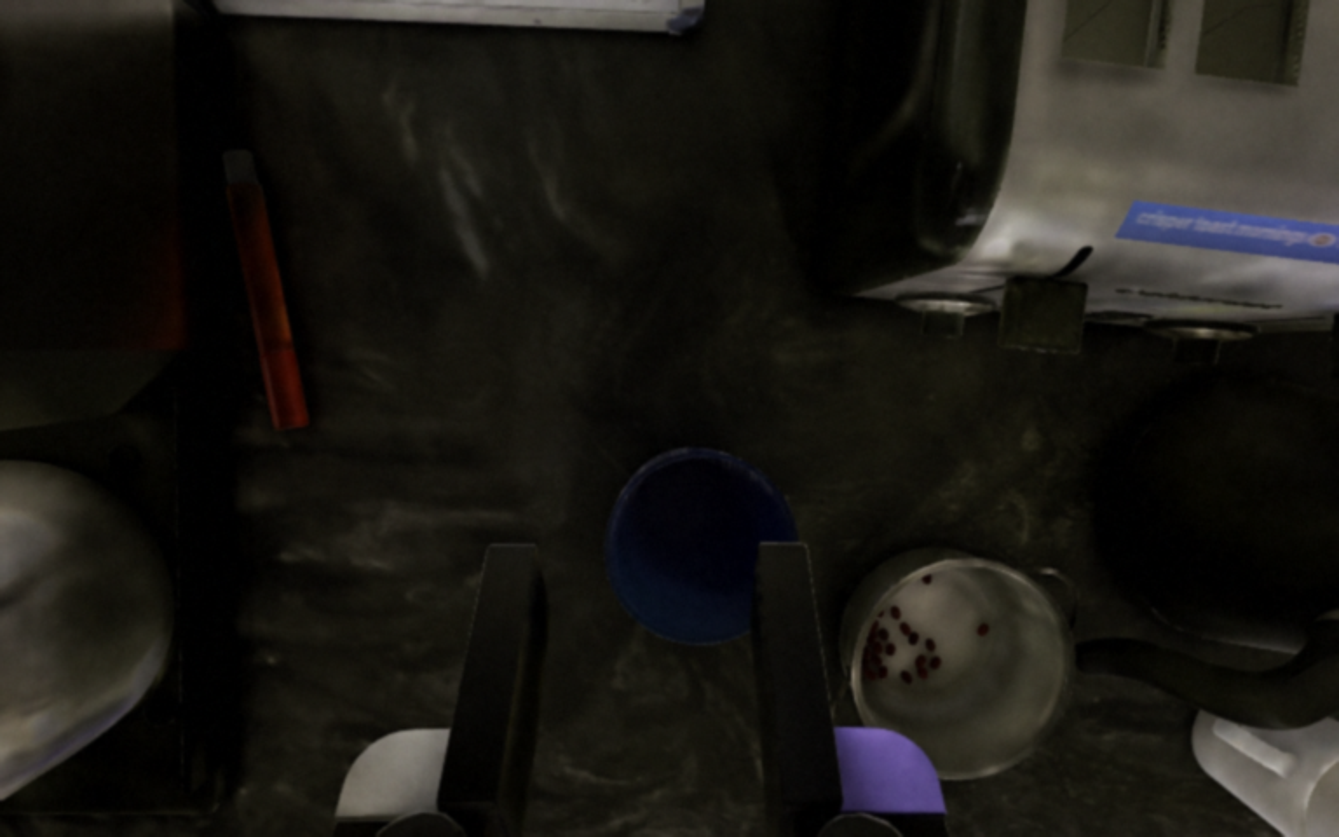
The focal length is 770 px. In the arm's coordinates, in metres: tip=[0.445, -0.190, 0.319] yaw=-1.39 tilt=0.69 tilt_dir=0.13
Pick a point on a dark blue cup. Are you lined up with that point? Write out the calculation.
Dark blue cup: at (696, 581)
Where the gripper would land if lowered vertically: (637, 419)
Gap right in the picture ≈ 0.031 m
Gap up in the picture ≈ -0.083 m
Picture right, in the arm's axes = (cos(yaw), sin(yaw)) = (cos(-1.39), sin(-1.39)) = (0.180, -0.984)
Picture up, in the arm's axes = (-sin(yaw), cos(yaw)) = (0.984, 0.180)
Move = gap right · picture right + gap up · picture up = 0.031 · (0.180, -0.984) + (-0.083) · (0.984, 0.180) = (-0.076, -0.045) m
New position = tip + move = (0.445, -0.190) + (-0.076, -0.045) = (0.369, -0.235) m
Distance to move = √((-0.076)² + (-0.045)²) = 0.088 m
Lined up (within 0.02 m)? 0.088 ≥ 0.02, so no
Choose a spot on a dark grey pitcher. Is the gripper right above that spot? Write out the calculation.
Dark grey pitcher: at (1207, 480)
Where the gripper would land if lowered vertically: (637, 419)
Gap right in the picture ≈ 0.299 m
Gap up in the picture ≈ -0.028 m
Picture right, in the arm's axes = (cos(yaw), sin(yaw)) = (cos(-1.39), sin(-1.39)) = (0.180, -0.984)
Picture up, in the arm's axes = (-sin(yaw), cos(yaw)) = (0.984, 0.180)
Move = gap right · picture right + gap up · picture up = 0.299 · (0.180, -0.984) + (-0.028) · (0.984, 0.180) = (0.026, -0.299) m
New position = tip + move = (0.445, -0.190) + (0.026, -0.299) = (0.471, -0.489) m
Distance to move = √(0.026² + (-0.299)²) = 0.300 m
Lined up (within 0.02 m)? 0.300 ≥ 0.02, so no
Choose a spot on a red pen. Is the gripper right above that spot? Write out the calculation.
Red pen: at (262, 304)
Where the gripper would land if lowered vertically: (637, 419)
Gap right in the picture ≈ -0.203 m
Gap up in the picture ≈ 0.064 m
Picture right, in the arm's axes = (cos(yaw), sin(yaw)) = (cos(-1.39), sin(-1.39)) = (0.180, -0.984)
Picture up, in the arm's axes = (-sin(yaw), cos(yaw)) = (0.984, 0.180)
Move = gap right · picture right + gap up · picture up = -0.203 · (0.180, -0.984) + 0.064 · (0.984, 0.180) = (0.026, 0.211) m
New position = tip + move = (0.445, -0.190) + (0.026, 0.211) = (0.471, 0.021) m
Distance to move = √(0.026² + 0.211²) = 0.213 m
Lined up (within 0.02 m)? 0.213 ≥ 0.02, so no
